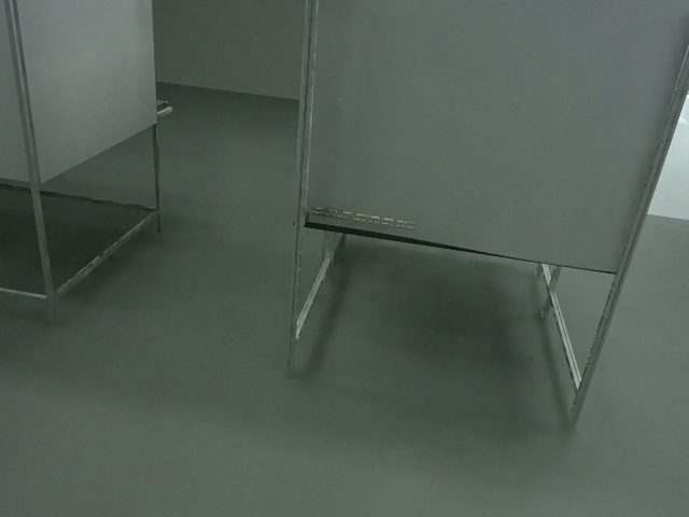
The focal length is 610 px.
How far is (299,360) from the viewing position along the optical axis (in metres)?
2.75

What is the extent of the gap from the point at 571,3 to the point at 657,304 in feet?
7.27

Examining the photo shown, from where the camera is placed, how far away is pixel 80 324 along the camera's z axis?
9.302 feet

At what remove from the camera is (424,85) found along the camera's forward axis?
2116mm

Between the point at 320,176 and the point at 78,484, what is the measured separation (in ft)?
4.44

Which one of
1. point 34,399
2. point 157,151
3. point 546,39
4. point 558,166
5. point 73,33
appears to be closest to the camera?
point 546,39

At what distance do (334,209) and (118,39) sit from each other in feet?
4.75

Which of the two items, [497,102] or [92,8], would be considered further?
[92,8]

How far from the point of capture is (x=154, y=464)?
2.13 metres

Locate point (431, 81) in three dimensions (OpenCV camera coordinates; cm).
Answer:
(29.7, -60.8, 210.6)

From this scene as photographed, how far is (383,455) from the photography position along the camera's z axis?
7.447ft

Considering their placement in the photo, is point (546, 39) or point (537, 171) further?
point (537, 171)

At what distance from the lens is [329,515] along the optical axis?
200.5cm

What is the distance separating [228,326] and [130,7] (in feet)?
5.34

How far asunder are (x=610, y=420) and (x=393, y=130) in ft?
4.98

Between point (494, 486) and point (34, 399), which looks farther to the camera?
point (34, 399)

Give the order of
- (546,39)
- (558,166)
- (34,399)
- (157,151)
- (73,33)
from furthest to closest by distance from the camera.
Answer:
(157,151) > (73,33) > (34,399) > (558,166) > (546,39)

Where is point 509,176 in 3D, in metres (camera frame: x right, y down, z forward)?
(0.589, -0.293, 2.186)

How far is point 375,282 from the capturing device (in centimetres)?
346.0

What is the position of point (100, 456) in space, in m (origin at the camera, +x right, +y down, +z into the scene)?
(-0.851, 0.689, 2.141)

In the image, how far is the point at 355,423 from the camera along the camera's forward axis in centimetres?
240.7

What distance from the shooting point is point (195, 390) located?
249.7 centimetres

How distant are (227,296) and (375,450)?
125.8 centimetres
